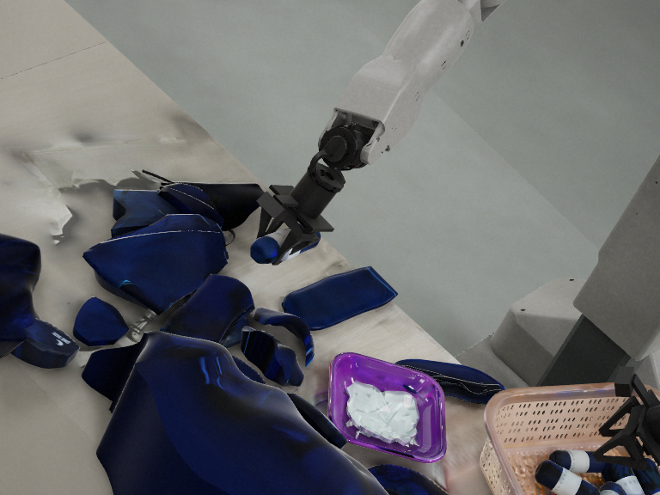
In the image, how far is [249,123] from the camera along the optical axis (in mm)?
4606

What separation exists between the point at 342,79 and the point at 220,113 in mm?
419

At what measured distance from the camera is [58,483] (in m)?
2.639

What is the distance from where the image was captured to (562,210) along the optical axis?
480.7cm

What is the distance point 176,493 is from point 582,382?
1296 mm

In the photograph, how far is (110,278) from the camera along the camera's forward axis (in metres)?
2.905

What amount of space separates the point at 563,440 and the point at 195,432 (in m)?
0.757

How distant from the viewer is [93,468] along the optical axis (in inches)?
105.51

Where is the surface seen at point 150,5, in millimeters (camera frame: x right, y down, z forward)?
(-446, -602, 4804)

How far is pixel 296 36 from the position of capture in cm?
493.4

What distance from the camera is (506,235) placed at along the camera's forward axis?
4.652 metres

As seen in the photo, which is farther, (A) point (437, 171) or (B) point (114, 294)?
(A) point (437, 171)

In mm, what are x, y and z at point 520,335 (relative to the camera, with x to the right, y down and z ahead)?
(382, 177, 3875)

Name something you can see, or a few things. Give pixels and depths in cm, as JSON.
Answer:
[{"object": "purple bowl", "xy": [419, 451], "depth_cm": 291.9}, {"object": "banded roll", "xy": [269, 243], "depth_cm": 297.7}]

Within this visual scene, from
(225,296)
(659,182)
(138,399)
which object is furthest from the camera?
(659,182)

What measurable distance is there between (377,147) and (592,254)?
189.5 cm

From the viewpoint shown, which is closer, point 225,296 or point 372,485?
point 372,485

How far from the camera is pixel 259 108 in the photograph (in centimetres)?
466.2
